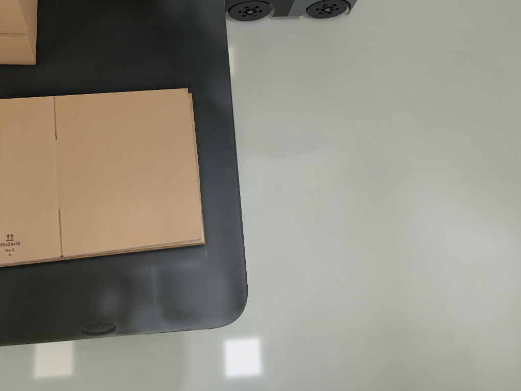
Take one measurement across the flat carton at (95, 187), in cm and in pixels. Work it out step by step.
True span ≈ 43.9 cm
Edges: (88, 94), (100, 252)
Span in pixels = sqrt((100 - 88)^2 + (252 - 94)^2) = 158 px
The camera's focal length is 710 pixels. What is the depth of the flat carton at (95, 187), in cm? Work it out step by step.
Depth = focal length * true span / span in pixels = 710 * 43.9 / 158 = 197.3 cm
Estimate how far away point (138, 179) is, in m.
1.912
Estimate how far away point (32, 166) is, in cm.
185.5
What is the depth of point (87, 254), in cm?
183.0
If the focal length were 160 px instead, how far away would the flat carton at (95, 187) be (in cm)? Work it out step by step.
Depth = focal length * true span / span in pixels = 160 * 43.9 / 158 = 44.5 cm
